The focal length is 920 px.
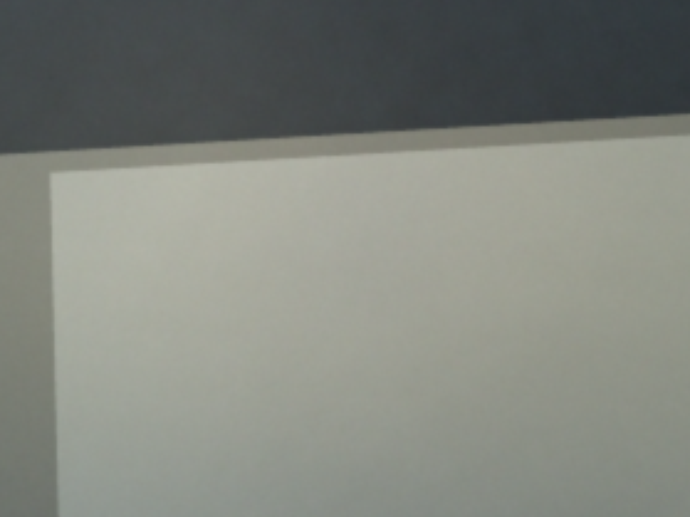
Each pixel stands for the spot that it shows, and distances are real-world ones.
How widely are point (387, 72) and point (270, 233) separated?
0.045 feet

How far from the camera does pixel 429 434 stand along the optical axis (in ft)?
0.200

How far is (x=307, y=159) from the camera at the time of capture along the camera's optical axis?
0.206 feet

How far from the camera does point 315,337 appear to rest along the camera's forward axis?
0.062 m

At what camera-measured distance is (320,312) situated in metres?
0.062

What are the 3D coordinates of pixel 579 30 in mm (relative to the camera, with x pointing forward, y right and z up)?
(63, 16, 16)

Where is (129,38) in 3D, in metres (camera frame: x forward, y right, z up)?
(0.064, -0.015, 0.015)

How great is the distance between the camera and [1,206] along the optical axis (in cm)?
6.3

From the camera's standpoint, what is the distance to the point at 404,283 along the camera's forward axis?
62 millimetres

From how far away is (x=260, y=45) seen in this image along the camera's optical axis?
0.209 feet

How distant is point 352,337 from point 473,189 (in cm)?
1.3

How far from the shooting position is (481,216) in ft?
0.203

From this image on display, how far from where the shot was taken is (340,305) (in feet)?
0.203

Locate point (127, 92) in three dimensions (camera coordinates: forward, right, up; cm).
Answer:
(6.4, -1.5, 1.2)

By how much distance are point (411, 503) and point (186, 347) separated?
18mm

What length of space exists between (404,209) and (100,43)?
0.95 inches
